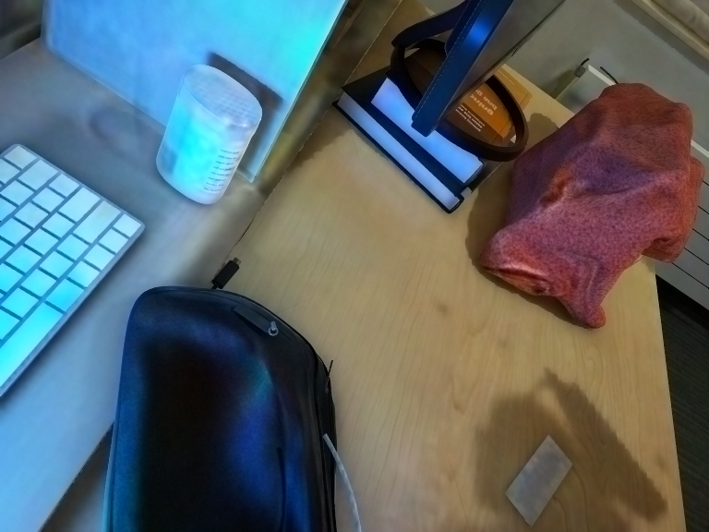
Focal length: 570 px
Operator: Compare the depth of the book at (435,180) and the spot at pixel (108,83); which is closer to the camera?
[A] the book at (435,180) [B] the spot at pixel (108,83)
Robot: B
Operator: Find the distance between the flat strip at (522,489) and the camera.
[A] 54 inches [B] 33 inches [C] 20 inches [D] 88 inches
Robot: C
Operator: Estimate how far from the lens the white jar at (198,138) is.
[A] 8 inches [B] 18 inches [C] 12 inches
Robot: B
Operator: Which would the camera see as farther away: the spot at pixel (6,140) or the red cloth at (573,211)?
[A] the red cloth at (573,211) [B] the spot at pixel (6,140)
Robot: A
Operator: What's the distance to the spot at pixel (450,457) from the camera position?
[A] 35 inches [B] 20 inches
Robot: B
